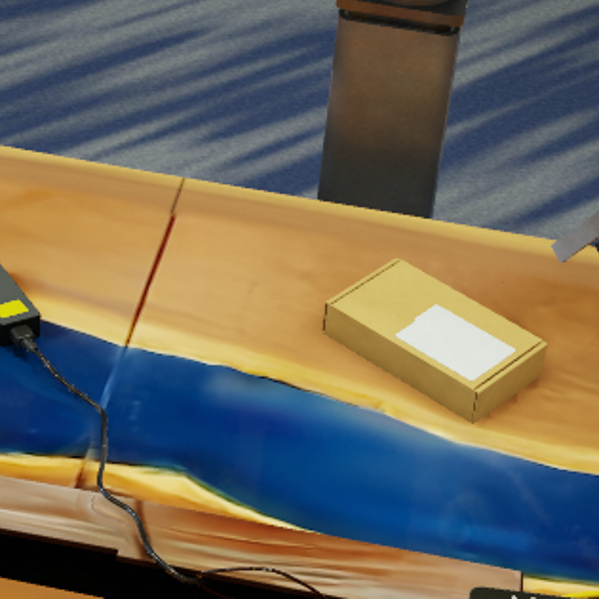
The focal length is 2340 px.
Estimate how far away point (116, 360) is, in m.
2.452
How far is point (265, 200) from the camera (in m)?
2.710
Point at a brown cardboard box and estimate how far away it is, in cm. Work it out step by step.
Pixel: (453, 343)
Edges: (349, 287), (520, 389)
Span in the image = √((520 - 349)² + (389 - 287)²) = 199 px
True span ≈ 21.6 cm
Distance = focal length × true span / span in the image = 2340 × 21.6 / 199 = 254.0 cm
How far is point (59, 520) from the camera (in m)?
2.224
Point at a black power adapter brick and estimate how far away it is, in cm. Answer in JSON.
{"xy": [16, 318], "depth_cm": 244.4}
